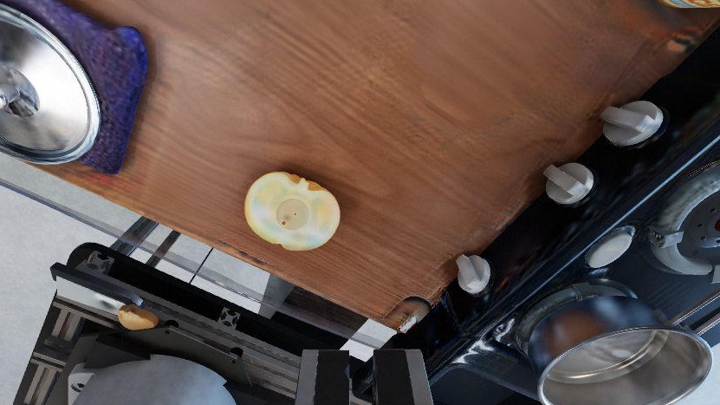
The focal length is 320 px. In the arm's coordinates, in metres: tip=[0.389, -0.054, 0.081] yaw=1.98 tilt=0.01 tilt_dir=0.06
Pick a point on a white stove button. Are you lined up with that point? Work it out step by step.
White stove button: at (613, 240)
Where the gripper would land: (354, 172)
Offset right in the image ≈ 0.159 m
Offset up in the image ≈ -0.024 m
Image right, in the arm's axes = (cos(yaw), sin(yaw)) = (cos(1.98), sin(1.98)) = (-0.398, 0.917)
Image up, in the arm's axes = (-sin(yaw), cos(yaw)) = (-0.917, -0.398)
Move = offset right × image right + offset up × image up = 0.159 × (-0.398, 0.917) + (-0.024) × (-0.917, -0.398) = (-0.041, 0.155) m
New position = tip + move = (0.389, -0.054) + (-0.041, 0.155) = (0.348, 0.101) m
Length of the move = √((-0.041)² + 0.155²) = 0.160 m
Lined up (within 0.02 m)? 0.160 ≥ 0.02, so no
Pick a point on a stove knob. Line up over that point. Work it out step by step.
Stove knob: at (561, 185)
Where the gripper would land: (354, 172)
Offset right in the image ≈ 0.131 m
Offset up in the image ≈ 0.003 m
Image right, in the arm's axes = (cos(yaw), sin(yaw)) = (cos(1.98), sin(1.98)) = (-0.398, 0.917)
Image up, in the arm's axes = (-sin(yaw), cos(yaw)) = (-0.917, -0.398)
Move = offset right × image right + offset up × image up = 0.131 × (-0.398, 0.917) + 0.003 × (-0.917, -0.398) = (-0.055, 0.119) m
New position = tip + move = (0.389, -0.054) + (-0.055, 0.119) = (0.334, 0.065) m
Length of the move = √((-0.055)² + 0.119²) = 0.131 m
Lined up before moving (within 0.02 m)? 0.131 ≥ 0.02, so no
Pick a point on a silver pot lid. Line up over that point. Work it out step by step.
Silver pot lid: at (3, 60)
Where the gripper would land: (354, 172)
Offset right in the image ≈ -0.199 m
Offset up in the image ≈ 0.080 m
Image right, in the arm's axes = (cos(yaw), sin(yaw)) = (cos(1.98), sin(1.98)) = (-0.398, 0.917)
Image up, in the arm's axes = (-sin(yaw), cos(yaw)) = (-0.917, -0.398)
Move = offset right × image right + offset up × image up = -0.199 × (-0.398, 0.917) + 0.080 × (-0.917, -0.398) = (0.006, -0.214) m
New position = tip + move = (0.389, -0.054) + (0.006, -0.214) = (0.395, -0.268) m
Length of the move = √(0.006² + (-0.214)²) = 0.214 m
Lined up before moving (within 0.02 m)? 0.214 ≥ 0.02, so no
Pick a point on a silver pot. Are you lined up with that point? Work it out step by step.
Silver pot: at (630, 365)
Where the gripper would land: (354, 172)
Offset right in the image ≈ 0.200 m
Offset up in the image ≈ -0.128 m
Image right, in the arm's axes = (cos(yaw), sin(yaw)) = (cos(1.98), sin(1.98)) = (-0.398, 0.917)
Image up, in the arm's axes = (-sin(yaw), cos(yaw)) = (-0.917, -0.398)
Move = offset right × image right + offset up × image up = 0.200 × (-0.398, 0.917) + (-0.128) × (-0.917, -0.398) = (0.038, 0.234) m
New position = tip + move = (0.389, -0.054) + (0.038, 0.234) = (0.427, 0.180) m
Length of the move = √(0.038² + 0.234²) = 0.237 m
Lined up (within 0.02 m)? 0.237 ≥ 0.02, so no
